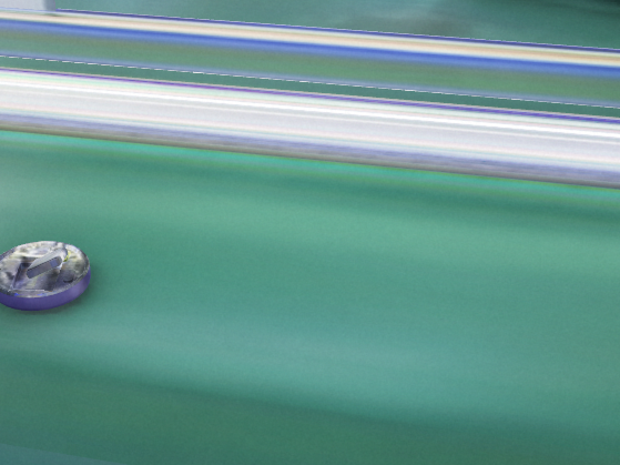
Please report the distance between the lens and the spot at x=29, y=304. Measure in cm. 51.4
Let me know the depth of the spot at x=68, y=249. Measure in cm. 54.4
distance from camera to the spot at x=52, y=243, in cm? 54.6
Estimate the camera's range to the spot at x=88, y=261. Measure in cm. 53.3
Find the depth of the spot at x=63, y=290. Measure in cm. 51.6
